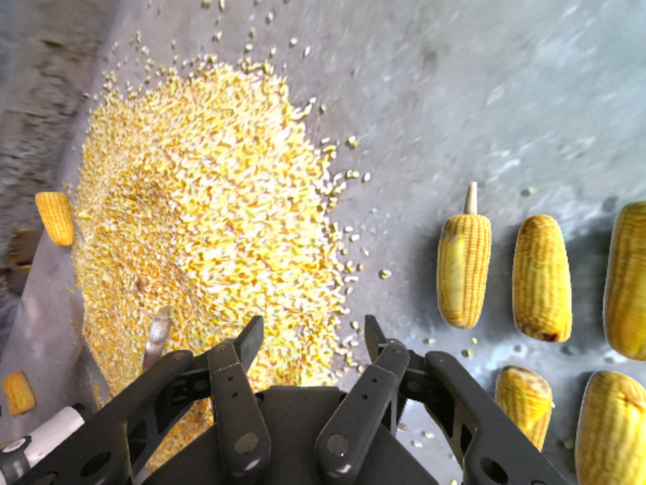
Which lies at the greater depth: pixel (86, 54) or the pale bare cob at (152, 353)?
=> pixel (86, 54)
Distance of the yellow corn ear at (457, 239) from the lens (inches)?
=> 10.2 inches
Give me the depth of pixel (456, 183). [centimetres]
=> 29.8 centimetres
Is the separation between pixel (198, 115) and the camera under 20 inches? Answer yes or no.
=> yes
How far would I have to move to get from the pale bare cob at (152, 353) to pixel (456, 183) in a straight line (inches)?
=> 25.6 inches
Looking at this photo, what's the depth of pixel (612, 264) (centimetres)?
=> 23.9 centimetres
